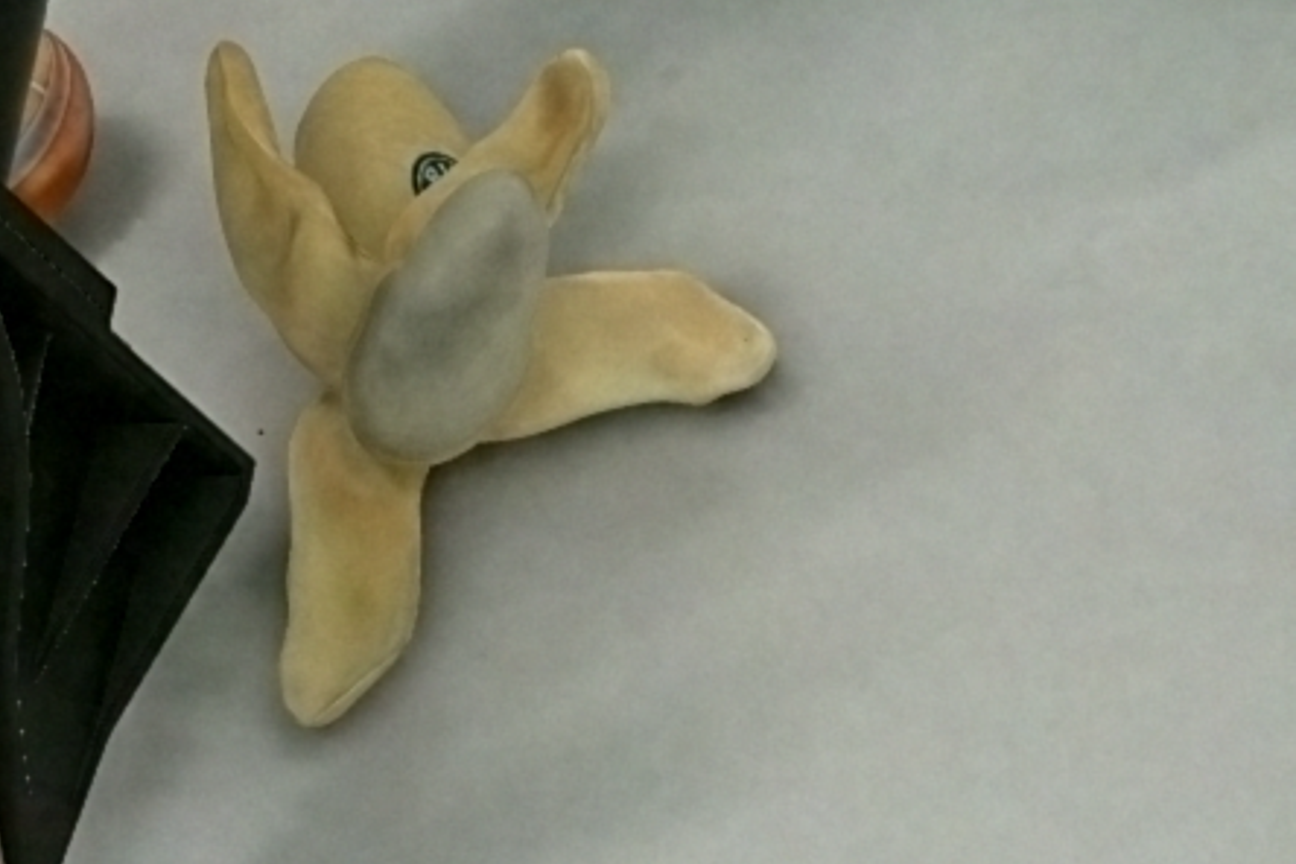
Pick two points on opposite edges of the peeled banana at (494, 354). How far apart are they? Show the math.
Physical span ≈ 8.0 cm
Edge pixels: (318, 377), (759, 321)
Apparent span = √((759 − 318)² + (377 − 321)²) = 445 px
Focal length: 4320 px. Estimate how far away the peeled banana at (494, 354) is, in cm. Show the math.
Distance from the camera = focal length × physical span / apparent span = 4320 × 8.0 / 445 = 77.7 cm
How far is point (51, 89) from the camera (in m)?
0.881
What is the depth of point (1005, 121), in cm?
81.6
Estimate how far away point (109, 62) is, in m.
0.937
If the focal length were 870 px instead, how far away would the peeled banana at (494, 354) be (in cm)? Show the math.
Distance from the camera = focal length × physical span / apparent span = 870 × 8.0 / 445 = 15.6 cm
